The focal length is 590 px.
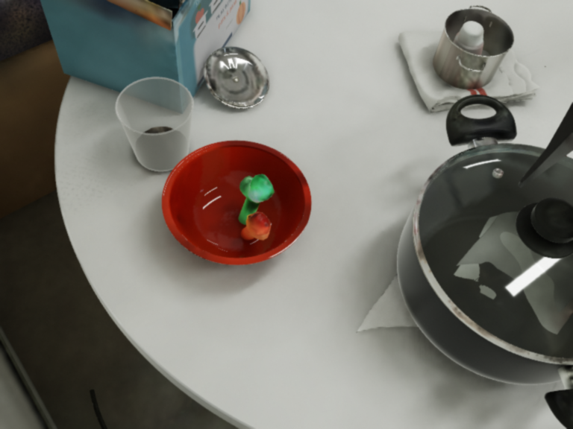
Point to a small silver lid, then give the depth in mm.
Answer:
[234, 69], 813 mm

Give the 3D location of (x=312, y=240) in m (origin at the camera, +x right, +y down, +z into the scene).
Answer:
(0.030, 0.031, 0.700)

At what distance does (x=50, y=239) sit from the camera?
150.7cm

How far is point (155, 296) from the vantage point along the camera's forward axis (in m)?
0.648

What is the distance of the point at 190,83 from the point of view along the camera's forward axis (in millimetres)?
777

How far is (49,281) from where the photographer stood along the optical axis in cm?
144.5

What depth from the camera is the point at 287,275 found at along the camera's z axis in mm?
673

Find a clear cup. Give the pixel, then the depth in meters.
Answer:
(162, 129), 0.758 meters

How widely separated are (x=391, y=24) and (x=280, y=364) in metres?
0.567

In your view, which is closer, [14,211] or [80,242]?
[80,242]

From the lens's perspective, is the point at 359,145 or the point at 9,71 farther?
the point at 9,71

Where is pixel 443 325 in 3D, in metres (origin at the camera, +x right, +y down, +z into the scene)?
(0.150, 0.106, 0.566)

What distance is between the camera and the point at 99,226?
68.9cm

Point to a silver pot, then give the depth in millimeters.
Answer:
(450, 54), 799 millimeters

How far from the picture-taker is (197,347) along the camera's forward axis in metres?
0.621

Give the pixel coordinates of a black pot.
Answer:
(418, 307)

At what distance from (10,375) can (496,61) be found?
3.501 feet

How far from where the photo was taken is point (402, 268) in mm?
618

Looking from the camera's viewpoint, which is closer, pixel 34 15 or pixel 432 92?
pixel 432 92

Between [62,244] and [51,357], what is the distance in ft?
0.969

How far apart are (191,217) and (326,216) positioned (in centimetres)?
16.2
